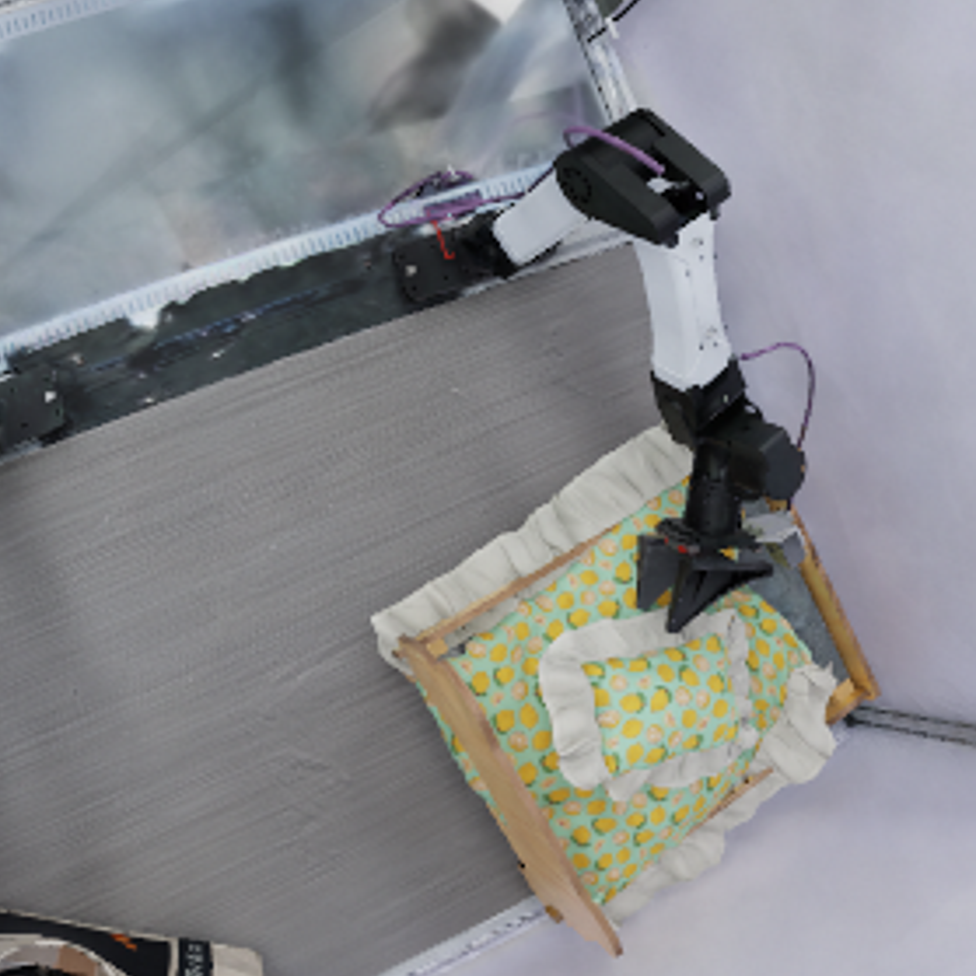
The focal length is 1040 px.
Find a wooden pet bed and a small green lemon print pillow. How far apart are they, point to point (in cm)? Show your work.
Wooden pet bed: pixel (494, 760), depth: about 93.3 cm
Small green lemon print pillow: pixel (610, 673), depth: about 103.6 cm
Difference across the image: about 12.3 cm
Depth difference = 103.6 - 93.3 = 10.3 cm
Distance = sqrt(difference across the image^2 + depth difference^2) = sqrt(12.3^2 + 10.3^2) = 16.0 cm
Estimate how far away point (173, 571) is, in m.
1.052
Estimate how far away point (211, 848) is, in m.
1.022
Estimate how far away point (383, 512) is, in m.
1.160
